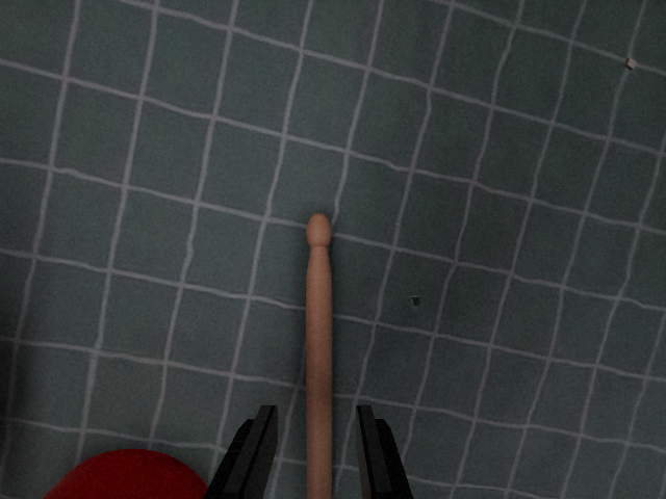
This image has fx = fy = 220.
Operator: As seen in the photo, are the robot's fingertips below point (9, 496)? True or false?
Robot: False.
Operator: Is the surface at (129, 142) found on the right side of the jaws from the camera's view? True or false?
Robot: False.
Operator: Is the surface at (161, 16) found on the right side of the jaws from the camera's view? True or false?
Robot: False.
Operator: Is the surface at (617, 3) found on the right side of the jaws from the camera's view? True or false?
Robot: True.
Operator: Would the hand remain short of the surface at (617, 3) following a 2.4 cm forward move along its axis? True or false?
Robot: True.
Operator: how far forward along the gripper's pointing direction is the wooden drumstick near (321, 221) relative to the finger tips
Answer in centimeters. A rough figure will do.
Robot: About 2 cm.
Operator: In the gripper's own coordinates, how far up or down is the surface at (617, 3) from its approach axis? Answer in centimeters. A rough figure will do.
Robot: Up by 23 cm.
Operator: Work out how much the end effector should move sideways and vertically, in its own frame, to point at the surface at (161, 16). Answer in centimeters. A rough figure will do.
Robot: Left by 8 cm, up by 21 cm.
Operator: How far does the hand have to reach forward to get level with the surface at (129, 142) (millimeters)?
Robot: About 31 mm.
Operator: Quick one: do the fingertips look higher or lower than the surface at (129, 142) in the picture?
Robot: Lower.
